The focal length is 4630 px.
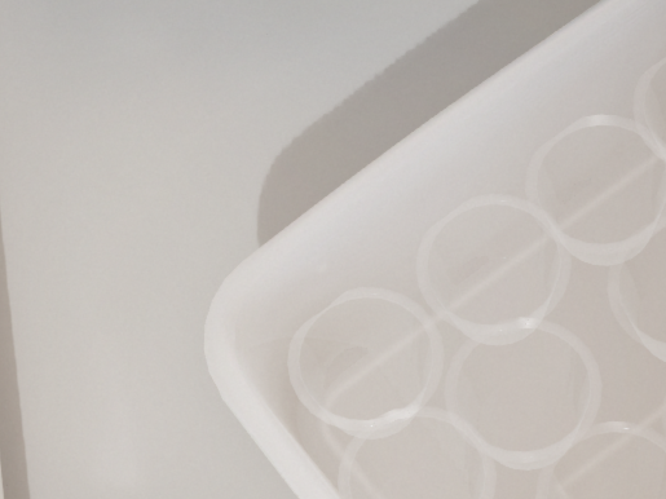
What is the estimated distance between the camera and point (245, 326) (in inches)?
52.69

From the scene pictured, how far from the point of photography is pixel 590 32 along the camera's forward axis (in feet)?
4.48

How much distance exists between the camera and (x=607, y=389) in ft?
4.54

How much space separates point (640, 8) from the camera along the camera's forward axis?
1372 mm

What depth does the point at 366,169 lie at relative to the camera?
1.35m

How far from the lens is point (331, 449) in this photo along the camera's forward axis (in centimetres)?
138.2

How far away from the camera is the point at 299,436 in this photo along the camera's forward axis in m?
1.38

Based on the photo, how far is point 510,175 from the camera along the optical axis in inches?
54.60

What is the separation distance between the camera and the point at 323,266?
1357mm
